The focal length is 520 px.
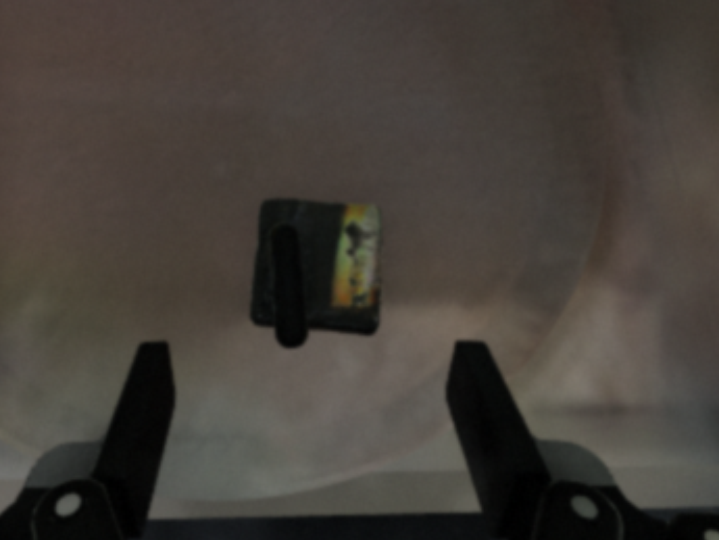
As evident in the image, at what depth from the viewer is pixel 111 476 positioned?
9.1 centimetres

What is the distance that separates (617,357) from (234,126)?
0.169m

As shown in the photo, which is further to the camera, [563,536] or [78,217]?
[78,217]

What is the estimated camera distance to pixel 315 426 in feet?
0.579

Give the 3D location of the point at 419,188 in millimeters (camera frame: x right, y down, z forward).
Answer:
(21, -32, 203)

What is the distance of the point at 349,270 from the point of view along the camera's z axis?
0.580 feet

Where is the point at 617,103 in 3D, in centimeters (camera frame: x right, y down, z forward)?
(10.9, -7.3, 24.0)

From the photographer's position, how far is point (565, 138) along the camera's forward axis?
0.214 metres

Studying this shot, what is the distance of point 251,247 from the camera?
0.187m

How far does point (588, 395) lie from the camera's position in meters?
0.206

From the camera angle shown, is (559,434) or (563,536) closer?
(563,536)

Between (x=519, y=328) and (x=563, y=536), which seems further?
(x=519, y=328)

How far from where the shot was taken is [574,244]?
0.199m

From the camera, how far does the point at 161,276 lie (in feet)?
0.589

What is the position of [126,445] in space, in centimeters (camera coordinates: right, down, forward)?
(-4.5, 3.3, 9.6)

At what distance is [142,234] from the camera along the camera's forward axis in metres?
0.182

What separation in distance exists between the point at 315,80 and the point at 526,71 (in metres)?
0.087

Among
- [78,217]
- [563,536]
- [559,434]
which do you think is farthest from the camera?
[559,434]

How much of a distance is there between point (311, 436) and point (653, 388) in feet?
0.419

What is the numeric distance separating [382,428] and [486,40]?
0.163 meters

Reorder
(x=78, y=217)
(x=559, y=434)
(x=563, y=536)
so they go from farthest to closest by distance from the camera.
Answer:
1. (x=559, y=434)
2. (x=78, y=217)
3. (x=563, y=536)

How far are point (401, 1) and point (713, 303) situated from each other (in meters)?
0.172

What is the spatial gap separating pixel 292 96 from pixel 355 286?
0.085 m
